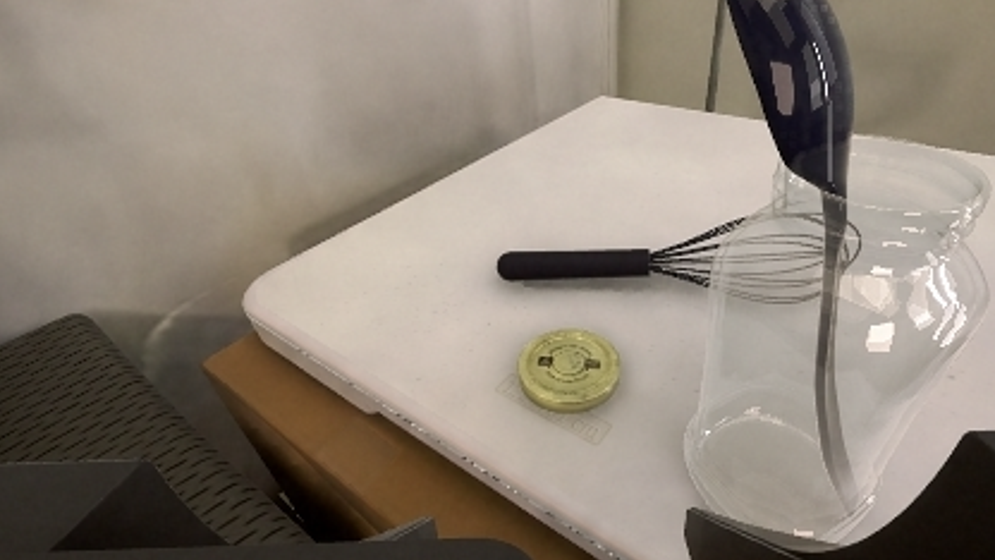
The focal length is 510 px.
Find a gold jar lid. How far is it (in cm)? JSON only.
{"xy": [572, 386], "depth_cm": 30.9}
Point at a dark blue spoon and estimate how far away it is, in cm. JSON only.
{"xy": [804, 111], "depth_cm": 14.9}
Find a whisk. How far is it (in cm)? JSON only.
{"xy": [575, 264], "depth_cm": 39.0}
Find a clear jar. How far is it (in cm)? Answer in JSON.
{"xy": [823, 290], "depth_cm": 15.8}
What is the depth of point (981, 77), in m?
0.829
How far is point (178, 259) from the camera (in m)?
0.572
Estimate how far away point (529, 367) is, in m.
0.324
